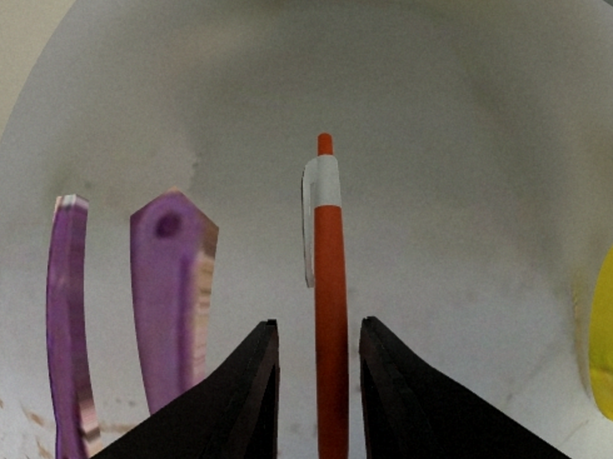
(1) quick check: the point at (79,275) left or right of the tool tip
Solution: left
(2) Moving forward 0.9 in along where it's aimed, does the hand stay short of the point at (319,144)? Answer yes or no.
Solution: yes
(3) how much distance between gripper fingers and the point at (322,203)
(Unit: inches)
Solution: roughly 1.7 in
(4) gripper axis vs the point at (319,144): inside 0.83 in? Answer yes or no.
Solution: no
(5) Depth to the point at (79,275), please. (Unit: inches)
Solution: roughly 4.0 in
